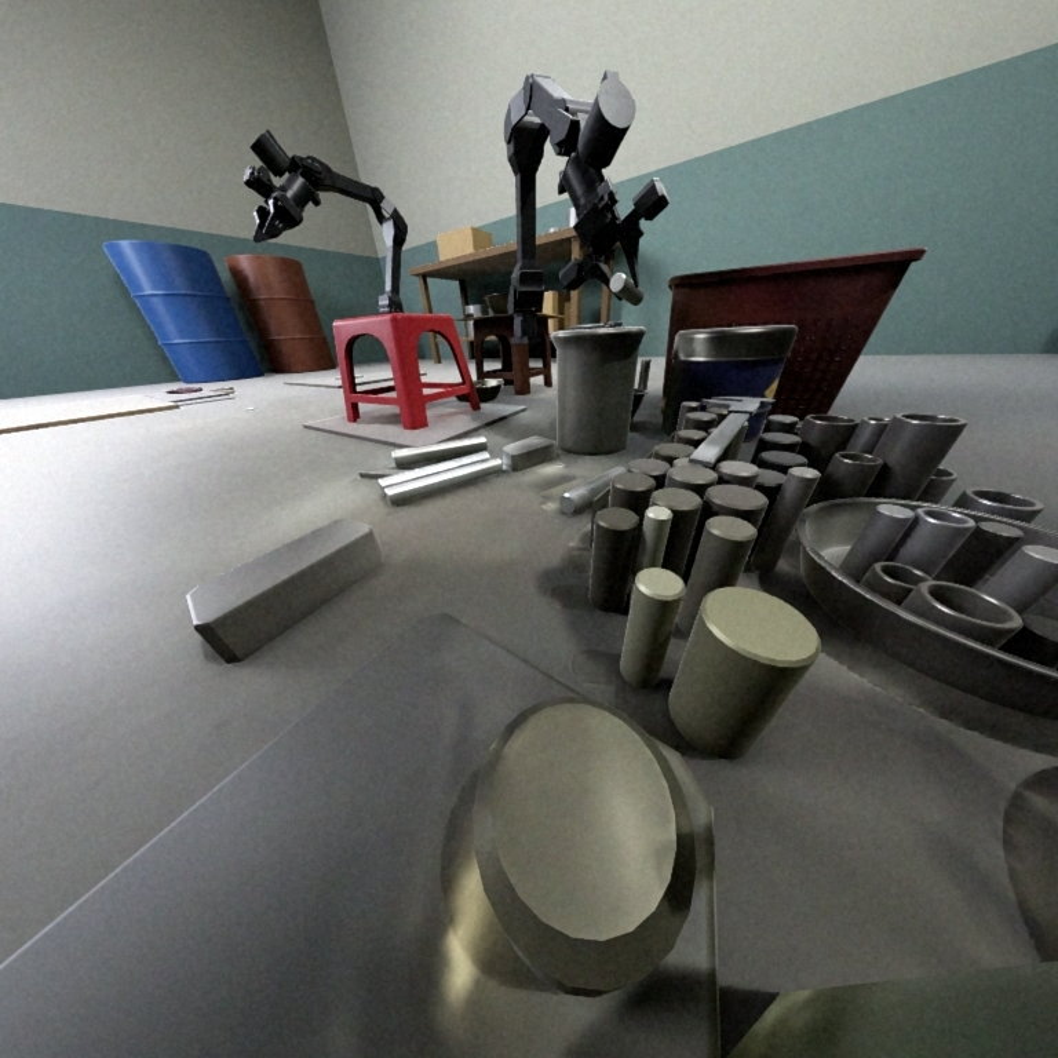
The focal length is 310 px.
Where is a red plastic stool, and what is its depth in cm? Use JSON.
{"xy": [409, 401], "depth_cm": 77.4}
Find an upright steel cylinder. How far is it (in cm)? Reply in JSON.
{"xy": [768, 644], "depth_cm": 13.3}
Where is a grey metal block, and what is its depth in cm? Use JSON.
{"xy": [340, 561], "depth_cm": 29.6}
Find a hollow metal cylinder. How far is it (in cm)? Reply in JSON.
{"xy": [904, 475], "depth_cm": 30.0}
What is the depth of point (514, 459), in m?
0.539
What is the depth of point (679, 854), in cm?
7.9
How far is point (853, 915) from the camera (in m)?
0.126
